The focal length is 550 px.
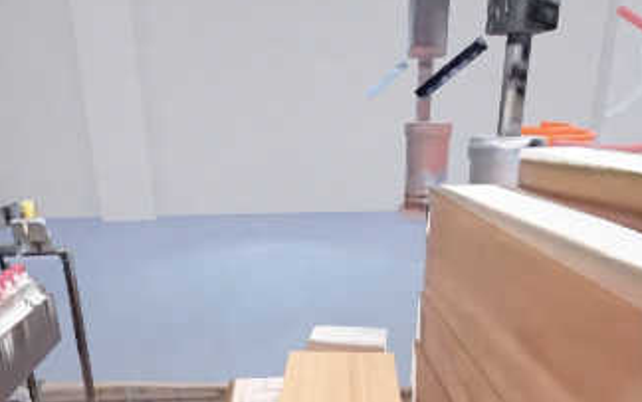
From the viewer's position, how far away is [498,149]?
0.469 meters

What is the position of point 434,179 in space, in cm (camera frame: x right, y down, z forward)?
(15.8, -2.3, 77.9)

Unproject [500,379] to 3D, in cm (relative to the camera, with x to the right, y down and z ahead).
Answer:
(6.3, 6.2, 18.3)

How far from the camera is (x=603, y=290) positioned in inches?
4.93

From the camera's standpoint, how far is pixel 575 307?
137 millimetres

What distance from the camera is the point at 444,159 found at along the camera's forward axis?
0.782 m

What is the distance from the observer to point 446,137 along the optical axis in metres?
0.778

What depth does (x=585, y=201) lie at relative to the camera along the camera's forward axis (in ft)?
0.743

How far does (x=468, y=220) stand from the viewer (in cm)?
22.0

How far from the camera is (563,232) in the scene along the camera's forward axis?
18.0cm

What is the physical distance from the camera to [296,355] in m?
0.215
